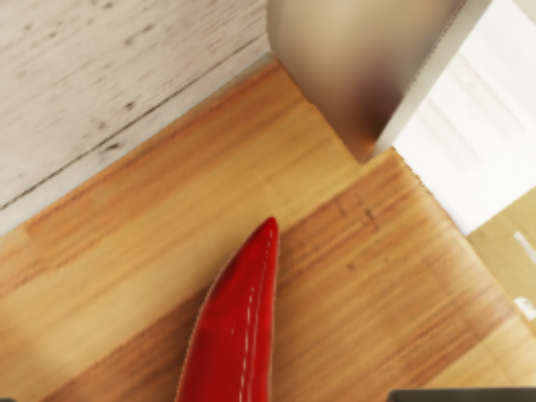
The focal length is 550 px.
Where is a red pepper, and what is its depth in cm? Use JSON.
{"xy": [240, 307], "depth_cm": 14.4}
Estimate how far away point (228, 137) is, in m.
0.180
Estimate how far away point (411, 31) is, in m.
0.114
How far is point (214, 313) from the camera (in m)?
0.145
